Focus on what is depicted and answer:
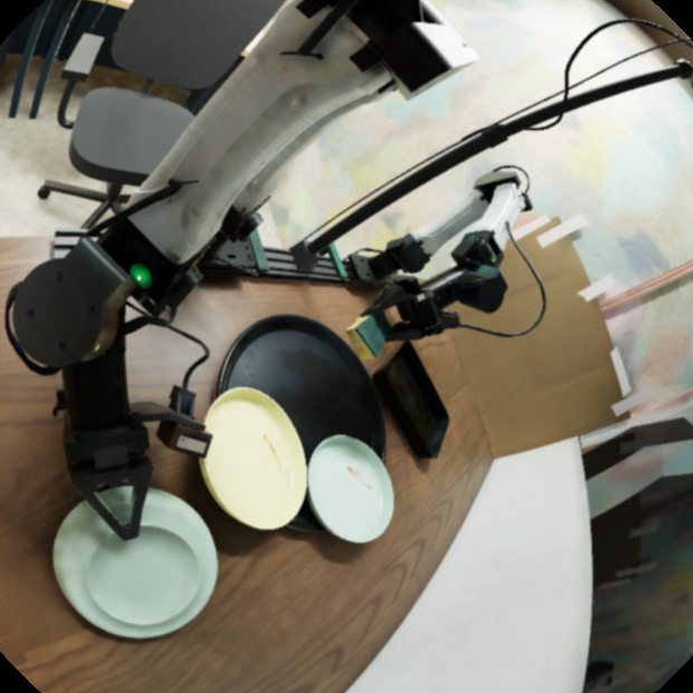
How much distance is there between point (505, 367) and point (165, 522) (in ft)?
3.972

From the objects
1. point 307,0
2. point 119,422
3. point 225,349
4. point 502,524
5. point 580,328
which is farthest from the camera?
point 580,328

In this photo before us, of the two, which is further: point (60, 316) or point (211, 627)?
point (211, 627)

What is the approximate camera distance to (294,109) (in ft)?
0.405

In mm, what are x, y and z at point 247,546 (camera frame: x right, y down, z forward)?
(-129, 260, 343)

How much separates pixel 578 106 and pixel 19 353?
2.216ft

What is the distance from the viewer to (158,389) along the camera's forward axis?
0.338 meters

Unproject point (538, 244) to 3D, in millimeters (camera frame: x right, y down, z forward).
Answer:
(731, -390, 1015)

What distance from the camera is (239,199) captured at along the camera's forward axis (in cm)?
28.5

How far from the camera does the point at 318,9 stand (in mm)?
85

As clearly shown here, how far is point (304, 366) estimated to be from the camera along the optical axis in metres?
0.545

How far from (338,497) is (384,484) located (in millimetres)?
110

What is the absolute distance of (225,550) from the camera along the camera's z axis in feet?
1.047

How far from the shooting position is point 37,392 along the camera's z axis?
0.219 metres

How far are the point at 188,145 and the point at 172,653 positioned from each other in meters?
0.478

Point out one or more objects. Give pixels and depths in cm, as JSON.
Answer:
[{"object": "black rectangular tray", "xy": [418, 395], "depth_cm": 82.3}, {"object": "pale yellow plate", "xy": [243, 448], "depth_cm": 37.4}]

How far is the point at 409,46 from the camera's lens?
92mm

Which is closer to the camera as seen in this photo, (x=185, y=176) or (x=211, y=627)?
(x=185, y=176)
